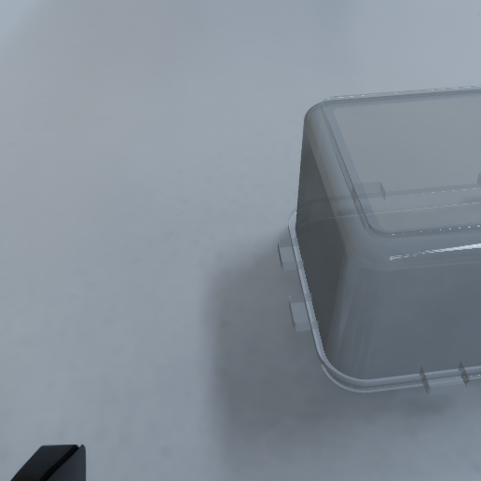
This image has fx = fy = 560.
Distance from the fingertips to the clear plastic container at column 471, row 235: 11.2 cm.
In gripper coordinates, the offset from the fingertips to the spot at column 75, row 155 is 14.9 cm left, 5.3 cm up and 27.6 cm forward.
